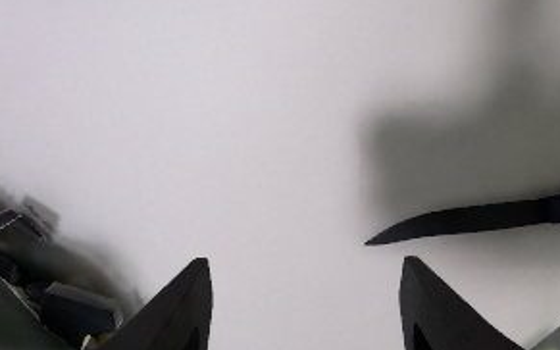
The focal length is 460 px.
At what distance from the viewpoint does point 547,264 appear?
0.872 ft

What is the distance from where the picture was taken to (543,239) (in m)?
0.26

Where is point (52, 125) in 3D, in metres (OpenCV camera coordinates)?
(-0.124, -0.028, 0.269)

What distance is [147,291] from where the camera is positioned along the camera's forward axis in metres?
0.30

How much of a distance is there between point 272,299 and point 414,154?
127 millimetres

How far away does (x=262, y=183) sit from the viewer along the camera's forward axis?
0.27 meters

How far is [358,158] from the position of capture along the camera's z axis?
0.838 ft

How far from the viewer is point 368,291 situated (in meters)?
0.28

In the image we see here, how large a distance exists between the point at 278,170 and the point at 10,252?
17.4 cm

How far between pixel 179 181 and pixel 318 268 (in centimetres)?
9.7

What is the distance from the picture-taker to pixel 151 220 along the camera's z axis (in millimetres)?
283

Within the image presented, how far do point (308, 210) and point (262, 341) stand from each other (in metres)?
0.10

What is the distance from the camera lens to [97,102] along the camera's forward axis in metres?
0.26

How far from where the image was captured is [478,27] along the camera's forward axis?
22.3 centimetres

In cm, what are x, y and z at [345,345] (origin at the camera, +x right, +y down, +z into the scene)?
(4.4, 11.0, 30.2)

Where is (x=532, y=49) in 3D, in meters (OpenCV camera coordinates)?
(0.130, -0.065, 0.224)

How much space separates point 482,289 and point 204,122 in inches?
7.63

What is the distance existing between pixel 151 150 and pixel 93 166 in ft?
0.12
